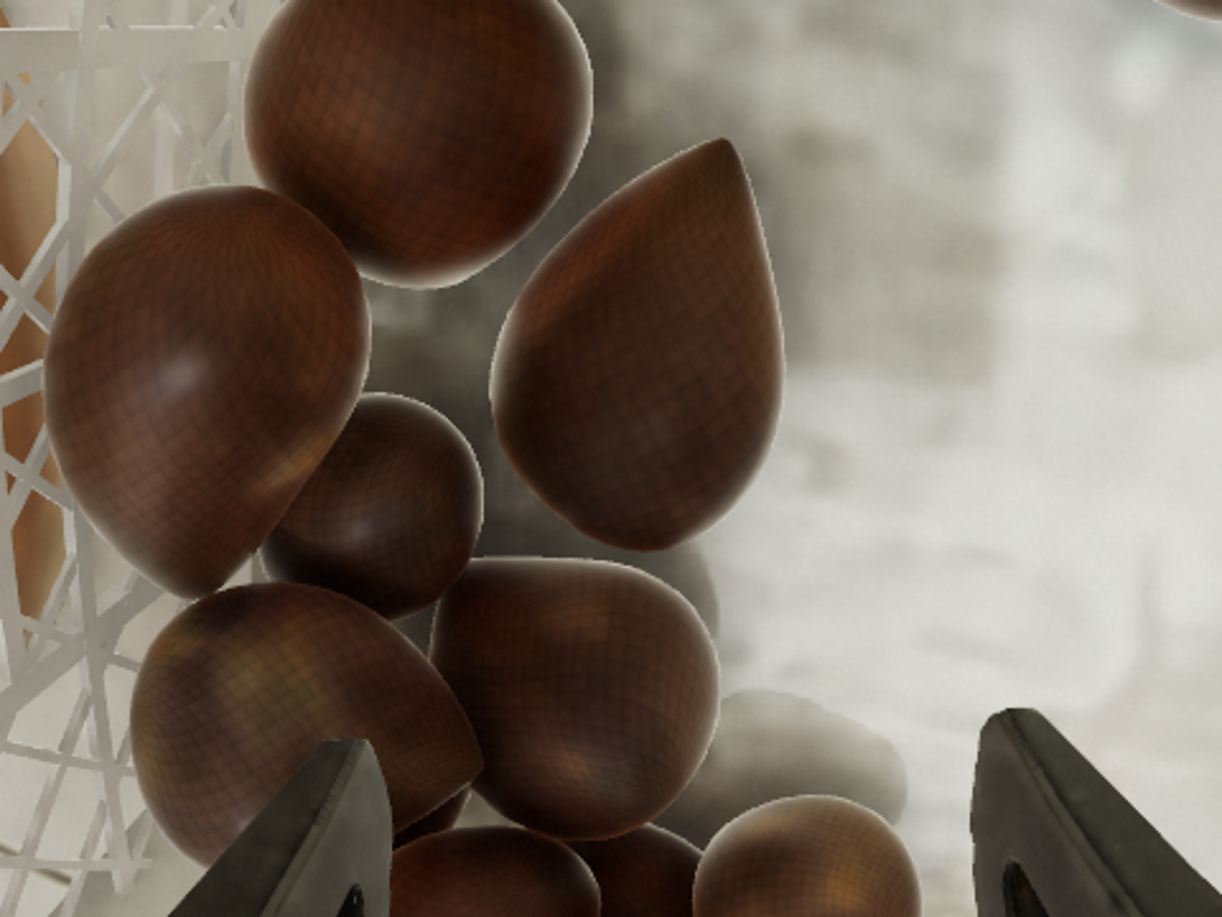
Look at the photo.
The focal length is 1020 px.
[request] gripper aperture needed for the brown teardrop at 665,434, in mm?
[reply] 46
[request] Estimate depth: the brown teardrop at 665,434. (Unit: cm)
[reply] 14.2
